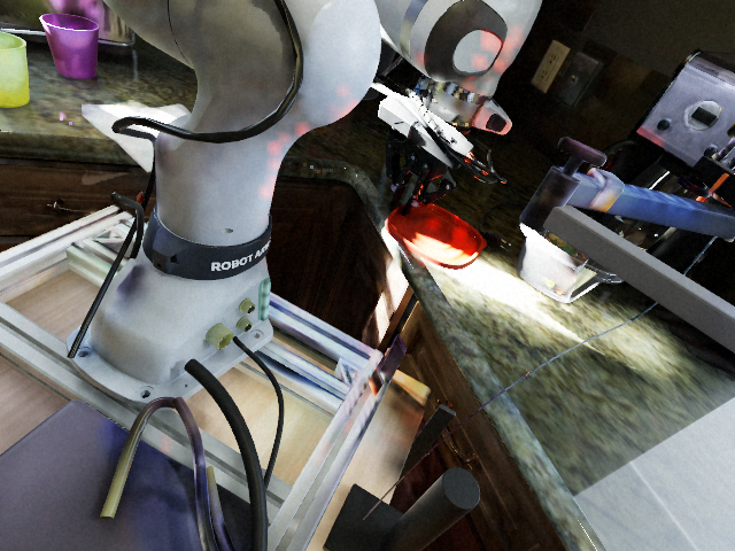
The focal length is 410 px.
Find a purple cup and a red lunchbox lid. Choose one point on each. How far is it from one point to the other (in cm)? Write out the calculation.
Purple cup: at (75, 61), depth ~ 71.4 cm
Red lunchbox lid: at (412, 231), depth ~ 67.8 cm
Gap in the image plane ~ 65.4 cm
Depth gap = 71.4 - 67.8 = 3.6 cm
Total distance = sqrt(gap in the image plane**2 + depth gap**2) = sqrt(65.4**2 + 3.6**2) = 65.5 cm
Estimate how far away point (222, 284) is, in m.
0.421
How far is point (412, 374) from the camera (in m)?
0.678
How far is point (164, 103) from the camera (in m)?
0.761
